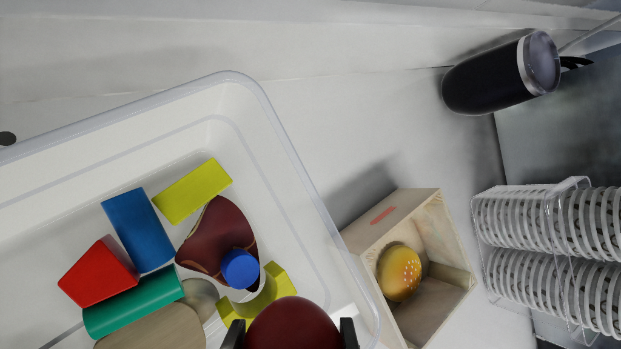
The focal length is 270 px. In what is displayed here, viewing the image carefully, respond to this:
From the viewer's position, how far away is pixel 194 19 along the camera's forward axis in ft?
0.49

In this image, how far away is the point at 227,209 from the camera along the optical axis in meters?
0.25

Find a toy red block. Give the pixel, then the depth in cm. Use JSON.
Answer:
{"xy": [96, 276], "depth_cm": 17.8}

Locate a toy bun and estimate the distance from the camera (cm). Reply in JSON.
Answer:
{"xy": [395, 283], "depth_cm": 32.1}

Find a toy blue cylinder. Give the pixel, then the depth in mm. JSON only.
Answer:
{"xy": [238, 268], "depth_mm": 225}

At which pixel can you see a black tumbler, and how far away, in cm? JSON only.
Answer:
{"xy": [495, 90], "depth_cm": 33.9}

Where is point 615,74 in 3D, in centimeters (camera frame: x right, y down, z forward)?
(38.3, -12.6, 33.7)

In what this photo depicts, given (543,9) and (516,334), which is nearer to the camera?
(543,9)

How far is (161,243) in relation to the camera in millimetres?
205

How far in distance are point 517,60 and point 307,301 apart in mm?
355

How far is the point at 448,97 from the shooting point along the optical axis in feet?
1.29

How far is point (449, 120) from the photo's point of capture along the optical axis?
0.42 meters

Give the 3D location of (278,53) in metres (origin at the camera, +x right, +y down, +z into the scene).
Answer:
(-0.026, -0.100, 0.221)

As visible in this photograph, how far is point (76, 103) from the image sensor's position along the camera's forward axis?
8.23 inches

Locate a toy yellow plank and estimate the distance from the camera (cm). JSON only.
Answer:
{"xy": [198, 192], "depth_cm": 22.7}

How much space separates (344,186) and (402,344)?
171mm

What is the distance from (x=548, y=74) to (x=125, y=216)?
473mm

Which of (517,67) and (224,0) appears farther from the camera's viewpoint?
(517,67)

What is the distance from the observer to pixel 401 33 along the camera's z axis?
0.24 metres

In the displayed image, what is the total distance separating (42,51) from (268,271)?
217 millimetres

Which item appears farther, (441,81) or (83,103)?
(441,81)

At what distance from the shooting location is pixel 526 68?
1.002 ft
